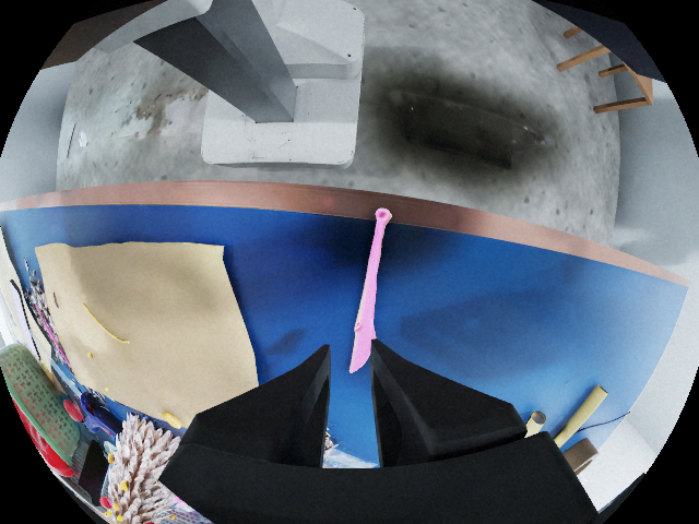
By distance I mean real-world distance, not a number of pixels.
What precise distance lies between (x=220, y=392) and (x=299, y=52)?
2.316 ft

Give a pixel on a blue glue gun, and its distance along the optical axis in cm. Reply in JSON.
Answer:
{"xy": [116, 421], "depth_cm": 18.9}

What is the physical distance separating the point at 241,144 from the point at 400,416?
2.638 ft

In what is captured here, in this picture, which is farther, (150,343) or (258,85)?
(258,85)

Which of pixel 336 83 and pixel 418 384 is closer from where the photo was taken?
pixel 418 384

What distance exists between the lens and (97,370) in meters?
0.169

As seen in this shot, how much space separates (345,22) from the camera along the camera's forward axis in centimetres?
44.9

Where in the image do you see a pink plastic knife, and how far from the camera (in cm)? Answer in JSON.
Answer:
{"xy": [383, 218], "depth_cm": 12.9}

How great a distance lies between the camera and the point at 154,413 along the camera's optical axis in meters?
0.180

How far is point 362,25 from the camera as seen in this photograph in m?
0.475

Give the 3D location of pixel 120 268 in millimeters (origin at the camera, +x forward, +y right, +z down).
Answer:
(133, -172, 5)

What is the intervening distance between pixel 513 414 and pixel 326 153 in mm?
738

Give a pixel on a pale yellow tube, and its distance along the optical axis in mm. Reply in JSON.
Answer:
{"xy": [595, 396], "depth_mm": 179}

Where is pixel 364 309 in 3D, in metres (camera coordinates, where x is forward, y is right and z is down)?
(0.144, 0.009, 0.028)

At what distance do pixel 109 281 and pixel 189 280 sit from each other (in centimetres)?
9.3

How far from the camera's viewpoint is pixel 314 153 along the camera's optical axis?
0.679m

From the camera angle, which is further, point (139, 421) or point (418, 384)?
point (139, 421)

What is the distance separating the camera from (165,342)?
0.152 meters

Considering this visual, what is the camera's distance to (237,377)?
15.4 centimetres

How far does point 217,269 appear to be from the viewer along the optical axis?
0.441 feet

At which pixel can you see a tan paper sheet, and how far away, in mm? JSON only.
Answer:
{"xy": [165, 304], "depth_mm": 143}
